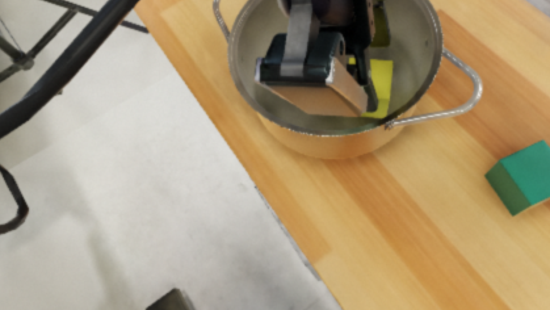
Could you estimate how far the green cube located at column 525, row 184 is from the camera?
0.222 metres
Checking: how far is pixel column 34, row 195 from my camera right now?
0.970 metres
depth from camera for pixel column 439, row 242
0.247 metres
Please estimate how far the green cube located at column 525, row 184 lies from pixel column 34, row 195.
1.030 metres
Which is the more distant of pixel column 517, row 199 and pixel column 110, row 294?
pixel column 110, row 294
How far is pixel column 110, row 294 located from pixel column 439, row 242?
0.784 metres
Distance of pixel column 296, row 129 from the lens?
0.221 metres
